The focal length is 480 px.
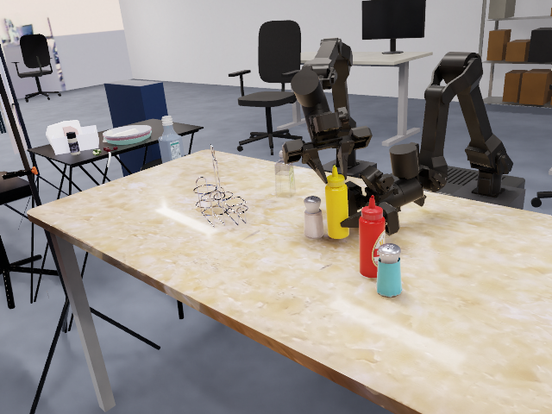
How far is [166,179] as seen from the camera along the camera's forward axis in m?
1.524

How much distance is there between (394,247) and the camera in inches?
31.75

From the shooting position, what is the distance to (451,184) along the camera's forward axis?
5.084ft

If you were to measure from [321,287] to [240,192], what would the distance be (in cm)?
55.6

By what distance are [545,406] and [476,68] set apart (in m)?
0.690

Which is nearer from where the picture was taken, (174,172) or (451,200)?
(451,200)

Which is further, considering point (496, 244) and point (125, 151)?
point (125, 151)

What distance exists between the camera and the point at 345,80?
51.02 inches

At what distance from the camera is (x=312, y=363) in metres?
0.707

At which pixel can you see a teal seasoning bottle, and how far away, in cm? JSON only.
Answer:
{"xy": [391, 286], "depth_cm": 82.1}

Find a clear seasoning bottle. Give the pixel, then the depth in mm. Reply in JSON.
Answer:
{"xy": [285, 171], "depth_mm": 1266}

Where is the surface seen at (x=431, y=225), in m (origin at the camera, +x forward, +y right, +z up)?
(1.080, 0.353, -0.042)

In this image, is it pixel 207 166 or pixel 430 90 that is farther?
pixel 207 166

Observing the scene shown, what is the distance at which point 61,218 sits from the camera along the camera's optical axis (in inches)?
50.57

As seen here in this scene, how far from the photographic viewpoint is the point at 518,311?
769 millimetres

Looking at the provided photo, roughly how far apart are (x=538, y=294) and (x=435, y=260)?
7.51 inches

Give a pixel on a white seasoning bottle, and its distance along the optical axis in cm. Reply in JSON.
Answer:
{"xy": [310, 222], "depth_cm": 104.8}

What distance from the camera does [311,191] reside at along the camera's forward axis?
1.336m

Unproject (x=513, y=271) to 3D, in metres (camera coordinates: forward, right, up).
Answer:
(0.880, 0.439, -0.119)

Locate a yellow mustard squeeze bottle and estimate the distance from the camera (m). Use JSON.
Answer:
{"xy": [334, 201], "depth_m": 0.985}

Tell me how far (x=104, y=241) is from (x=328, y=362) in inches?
26.20
